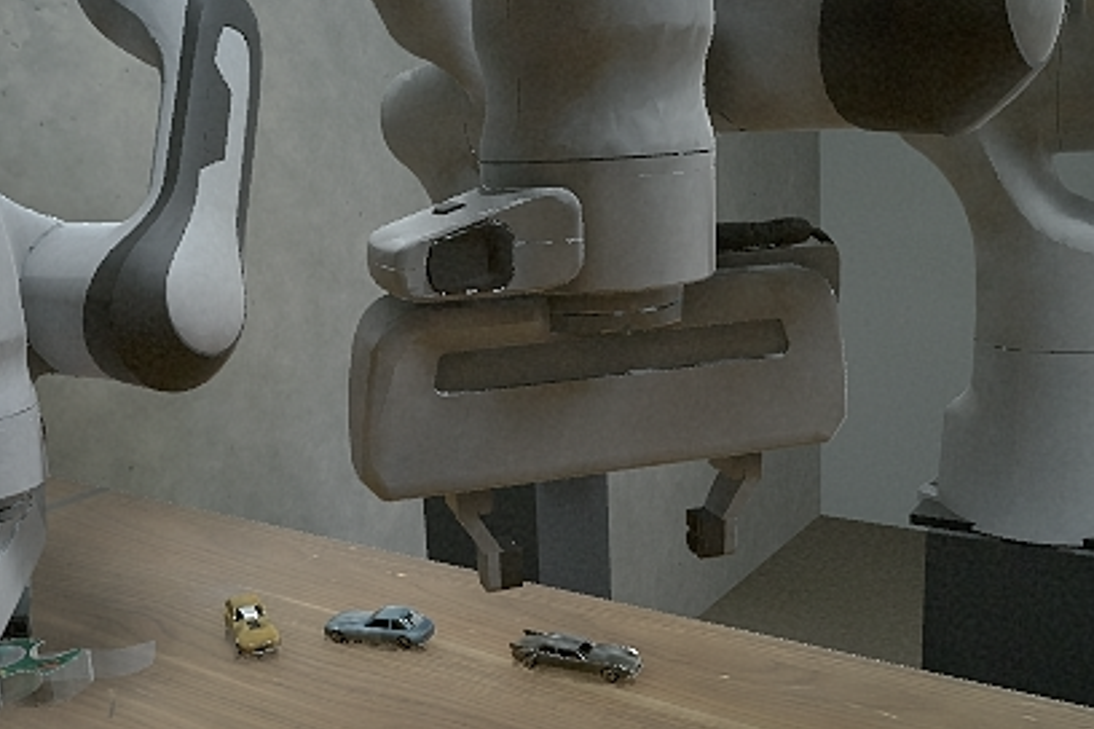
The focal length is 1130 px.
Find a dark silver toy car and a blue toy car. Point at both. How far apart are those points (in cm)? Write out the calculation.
Dark silver toy car: at (575, 655), depth: about 67.4 cm
Blue toy car: at (416, 625), depth: about 72.7 cm
Offset across the image: about 9.7 cm
Depth offset = 72.7 - 67.4 = 5.3 cm
Distance = sqrt(offset across the image^2 + depth offset^2) = sqrt(9.7^2 + 5.3^2) = 11.1 cm
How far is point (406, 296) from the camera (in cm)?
39.0
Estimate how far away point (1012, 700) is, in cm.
61.9
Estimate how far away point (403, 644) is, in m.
0.72
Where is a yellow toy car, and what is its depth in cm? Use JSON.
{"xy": [261, 633], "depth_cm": 73.1}
